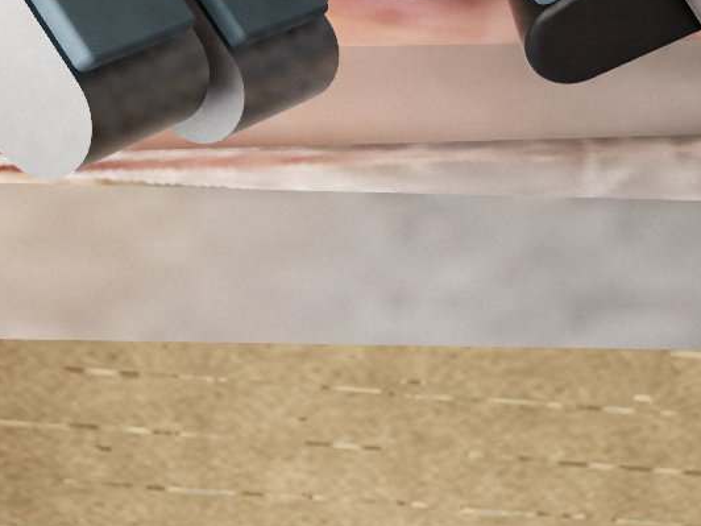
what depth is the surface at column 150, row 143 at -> about 12.1 in
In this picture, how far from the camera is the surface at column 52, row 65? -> about 6.7 in
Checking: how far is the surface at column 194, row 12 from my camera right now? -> about 7.7 in
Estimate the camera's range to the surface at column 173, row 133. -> about 12.0 in
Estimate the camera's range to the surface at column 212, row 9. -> about 7.7 in
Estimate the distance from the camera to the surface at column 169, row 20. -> about 7.2 in
